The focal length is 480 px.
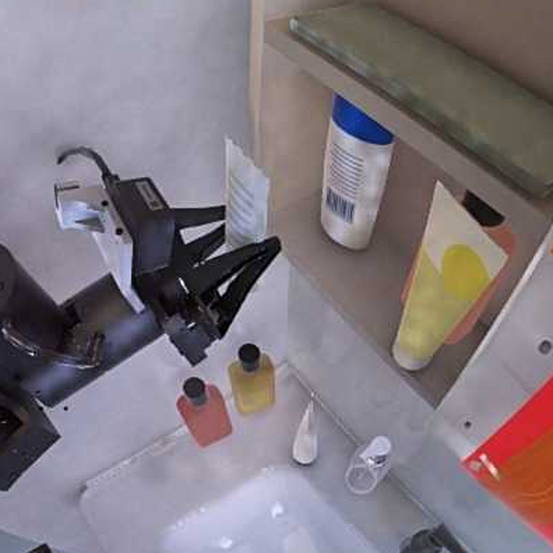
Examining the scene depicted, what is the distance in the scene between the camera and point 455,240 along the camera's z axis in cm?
25.8

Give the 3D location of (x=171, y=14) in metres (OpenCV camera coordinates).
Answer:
(-0.087, -0.189, 0.320)

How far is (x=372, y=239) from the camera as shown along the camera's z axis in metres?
0.437

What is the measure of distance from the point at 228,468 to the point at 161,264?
0.612m

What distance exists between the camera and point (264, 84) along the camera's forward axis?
1.114 ft

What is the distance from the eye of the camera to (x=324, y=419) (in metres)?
0.844

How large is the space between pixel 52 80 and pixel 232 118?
17.7 cm

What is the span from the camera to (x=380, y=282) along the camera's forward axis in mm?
407

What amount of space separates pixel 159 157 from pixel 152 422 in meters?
0.491

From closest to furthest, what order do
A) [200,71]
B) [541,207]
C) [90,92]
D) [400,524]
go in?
[541,207], [90,92], [200,71], [400,524]

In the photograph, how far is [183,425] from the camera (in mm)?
831

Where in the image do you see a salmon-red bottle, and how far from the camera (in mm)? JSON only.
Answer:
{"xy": [203, 425], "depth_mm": 733}

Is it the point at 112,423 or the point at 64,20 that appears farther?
the point at 112,423

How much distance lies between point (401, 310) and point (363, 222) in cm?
8.0

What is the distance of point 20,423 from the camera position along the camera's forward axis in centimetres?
28.8

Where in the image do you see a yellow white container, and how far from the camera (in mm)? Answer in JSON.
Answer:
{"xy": [436, 307], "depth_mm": 290}

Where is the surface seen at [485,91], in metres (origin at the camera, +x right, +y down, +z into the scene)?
(0.112, -0.100, 0.232)

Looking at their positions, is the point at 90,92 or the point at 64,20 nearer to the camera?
the point at 64,20

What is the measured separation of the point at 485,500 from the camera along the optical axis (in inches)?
21.65
